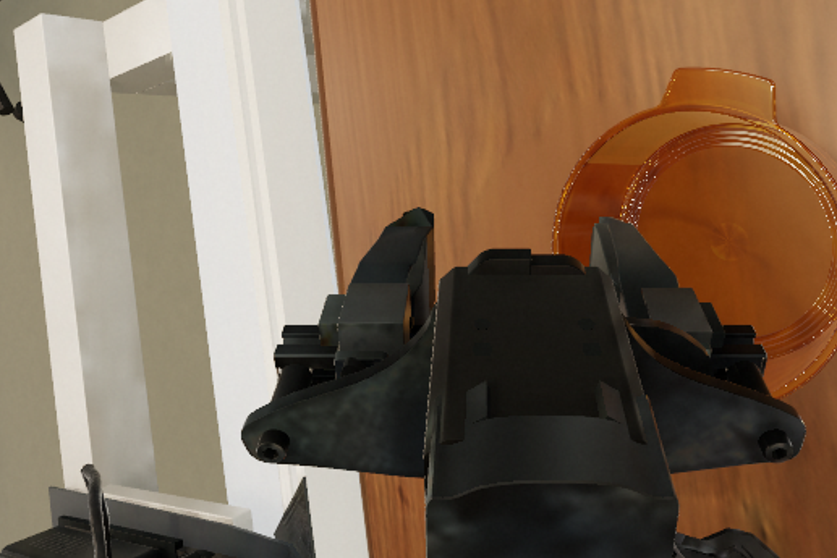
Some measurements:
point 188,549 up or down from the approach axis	down
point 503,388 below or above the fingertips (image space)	below
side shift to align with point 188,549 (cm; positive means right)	-16.0
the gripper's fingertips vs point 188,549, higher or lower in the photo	higher
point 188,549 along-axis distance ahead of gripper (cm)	9.1
